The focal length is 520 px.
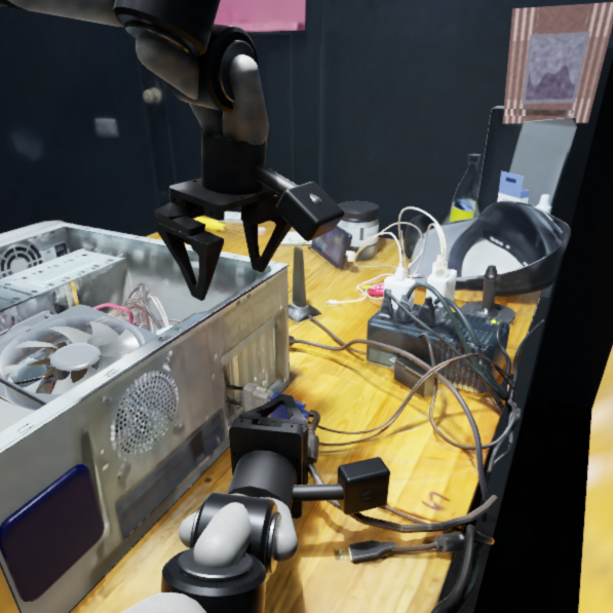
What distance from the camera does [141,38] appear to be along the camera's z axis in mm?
351

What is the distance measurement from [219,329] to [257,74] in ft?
0.798

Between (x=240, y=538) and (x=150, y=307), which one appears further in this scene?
(x=150, y=307)

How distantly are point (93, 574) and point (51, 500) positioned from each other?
0.107m

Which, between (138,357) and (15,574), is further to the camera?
(138,357)

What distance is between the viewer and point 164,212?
45.1 centimetres

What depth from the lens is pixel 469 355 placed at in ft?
1.981

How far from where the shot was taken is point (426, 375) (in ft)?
1.964

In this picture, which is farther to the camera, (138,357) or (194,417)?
(194,417)

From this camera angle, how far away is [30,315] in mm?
703

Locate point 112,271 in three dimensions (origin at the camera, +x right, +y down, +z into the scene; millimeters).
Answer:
(-300, -54, 789)

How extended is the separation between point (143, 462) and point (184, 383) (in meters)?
0.082

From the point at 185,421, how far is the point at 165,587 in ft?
0.738

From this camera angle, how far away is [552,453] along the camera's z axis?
0.949m

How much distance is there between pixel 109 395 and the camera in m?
0.403

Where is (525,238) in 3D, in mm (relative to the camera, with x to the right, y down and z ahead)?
(409, -125, 999)

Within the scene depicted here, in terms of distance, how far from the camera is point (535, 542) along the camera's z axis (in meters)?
0.768
